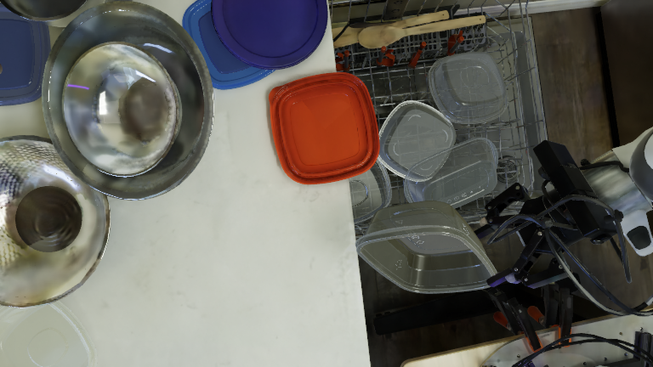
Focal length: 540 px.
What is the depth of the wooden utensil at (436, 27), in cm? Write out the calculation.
Real size ≈ 30.6 cm
Opposite edges: (358, 39), (485, 21)
Apparent size = √((485 − 358)² + (39 − 21)²) = 128 px
Depth = focal length × real size ÷ apparent size = 540 × 30.6 ÷ 128 = 129.1 cm
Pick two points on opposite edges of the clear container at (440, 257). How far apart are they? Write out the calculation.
Real size ≈ 16.4 cm
Opposite edges: (358, 254), (481, 242)
Apparent size = √((481 − 358)² + (254 − 242)²) = 124 px
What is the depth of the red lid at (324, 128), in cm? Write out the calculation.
Real size ≈ 17.8 cm
Opposite edges: (314, 75), (335, 181)
Apparent size = √((335 − 314)² + (181 − 75)²) = 108 px
Depth = focal length × real size ÷ apparent size = 540 × 17.8 ÷ 108 = 89.0 cm
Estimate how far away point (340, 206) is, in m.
0.902
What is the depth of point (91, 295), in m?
0.895
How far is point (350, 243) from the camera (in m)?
0.901
